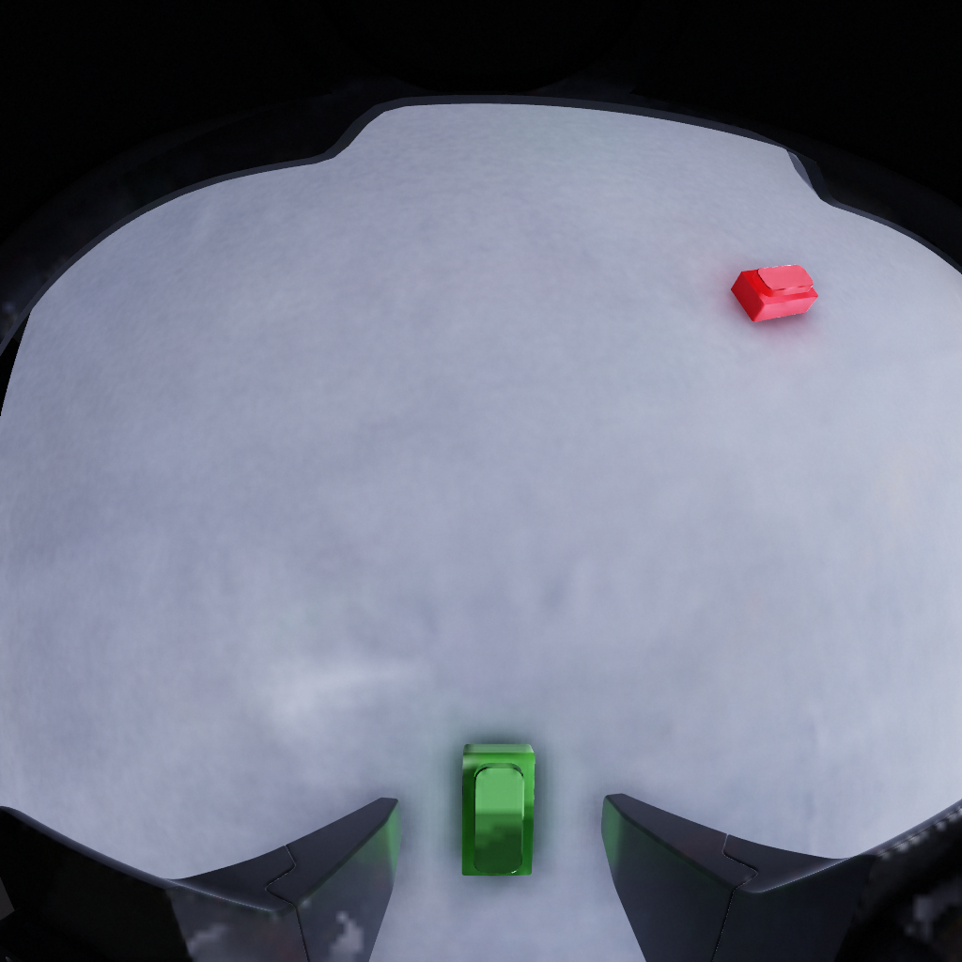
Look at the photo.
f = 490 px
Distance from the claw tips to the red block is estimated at 0.179 meters.
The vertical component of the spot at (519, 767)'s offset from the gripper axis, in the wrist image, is 0.011 meters up.
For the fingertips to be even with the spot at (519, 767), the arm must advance 0.006 meters.
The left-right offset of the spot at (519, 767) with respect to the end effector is 0.004 meters right.
